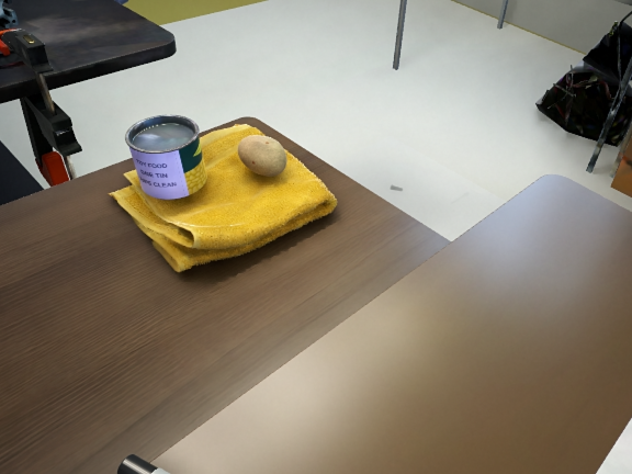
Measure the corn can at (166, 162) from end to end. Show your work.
Real span ≈ 8.6 cm
Edges: (158, 115), (173, 199)
Apparent span = √((173 − 158)² + (199 − 115)²) = 85 px
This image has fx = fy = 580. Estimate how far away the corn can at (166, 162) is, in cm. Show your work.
Depth = focal length × real span ÷ apparent span = 580 × 8.6 ÷ 85 = 58.7 cm
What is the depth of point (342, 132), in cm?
205.7
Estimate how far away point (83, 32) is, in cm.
69.6
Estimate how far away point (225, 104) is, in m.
2.102
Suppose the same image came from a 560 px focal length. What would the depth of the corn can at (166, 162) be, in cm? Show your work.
Depth = focal length × real span ÷ apparent span = 560 × 8.6 ÷ 85 = 56.7 cm
